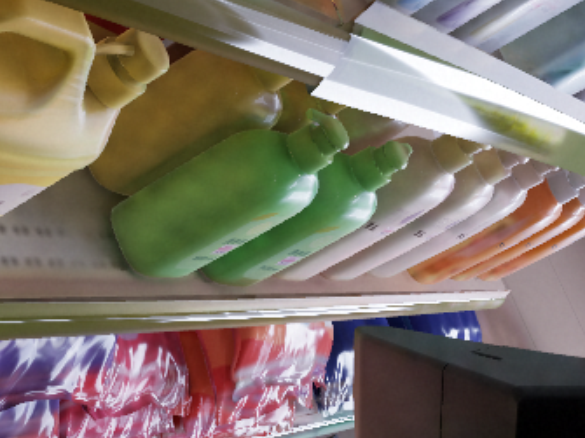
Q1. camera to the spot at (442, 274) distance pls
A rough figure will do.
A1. 147 centimetres

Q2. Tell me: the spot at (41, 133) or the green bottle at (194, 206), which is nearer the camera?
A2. the spot at (41, 133)

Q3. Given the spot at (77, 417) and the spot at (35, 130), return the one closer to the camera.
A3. the spot at (35, 130)

